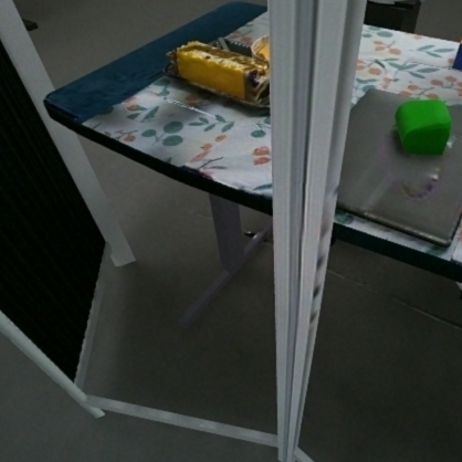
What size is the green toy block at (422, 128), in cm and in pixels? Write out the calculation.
Real span ≈ 7.8 cm
Edges: (422, 99), (422, 154)
Span in pixels = 154 - 99 = 55 px
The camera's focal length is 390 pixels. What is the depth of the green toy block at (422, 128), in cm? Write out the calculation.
Depth = focal length · real span / span in pixels = 390 · 7.8 / 55 = 55.3 cm
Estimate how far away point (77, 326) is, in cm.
103.2
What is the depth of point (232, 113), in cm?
66.1
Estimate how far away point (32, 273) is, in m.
0.843
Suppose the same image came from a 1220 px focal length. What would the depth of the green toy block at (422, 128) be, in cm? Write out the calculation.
Depth = focal length · real span / span in pixels = 1220 · 7.8 / 55 = 173.0 cm
